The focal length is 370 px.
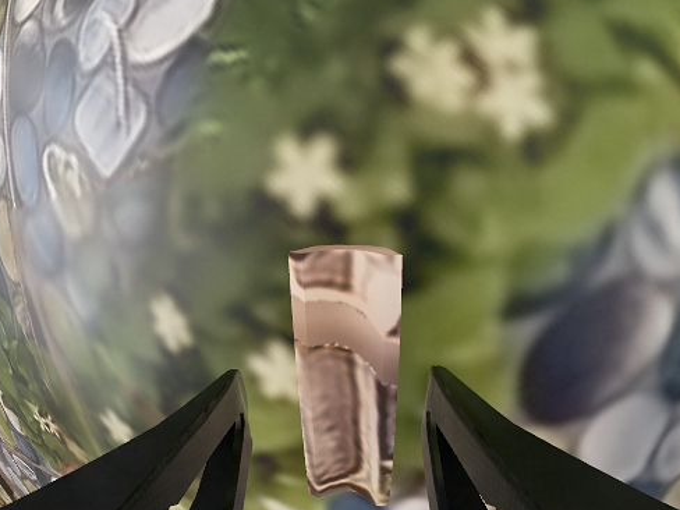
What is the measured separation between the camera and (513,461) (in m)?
0.047

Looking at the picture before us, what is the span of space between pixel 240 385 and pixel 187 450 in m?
0.037

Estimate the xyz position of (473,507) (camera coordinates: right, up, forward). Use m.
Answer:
(0.032, -0.059, 0.069)

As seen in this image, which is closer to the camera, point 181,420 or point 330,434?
point 181,420

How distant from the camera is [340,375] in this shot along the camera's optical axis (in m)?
0.108

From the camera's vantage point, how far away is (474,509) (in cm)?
6.9

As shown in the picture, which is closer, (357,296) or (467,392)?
(467,392)

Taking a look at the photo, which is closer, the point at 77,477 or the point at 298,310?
the point at 77,477

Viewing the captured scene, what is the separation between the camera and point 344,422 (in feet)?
0.368

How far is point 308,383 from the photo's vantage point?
105 millimetres

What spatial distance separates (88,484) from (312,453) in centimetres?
8.5

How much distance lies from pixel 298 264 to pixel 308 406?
0.045 m

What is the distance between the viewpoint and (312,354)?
4.08 inches

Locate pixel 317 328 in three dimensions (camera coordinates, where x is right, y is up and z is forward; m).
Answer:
(-0.006, -0.021, 0.103)

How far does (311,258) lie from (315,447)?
64mm

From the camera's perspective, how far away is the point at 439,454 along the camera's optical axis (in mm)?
80

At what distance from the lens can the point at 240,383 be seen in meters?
0.093

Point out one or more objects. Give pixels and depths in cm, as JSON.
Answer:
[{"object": "small brown offcut", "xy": [365, 283], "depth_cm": 9.9}]
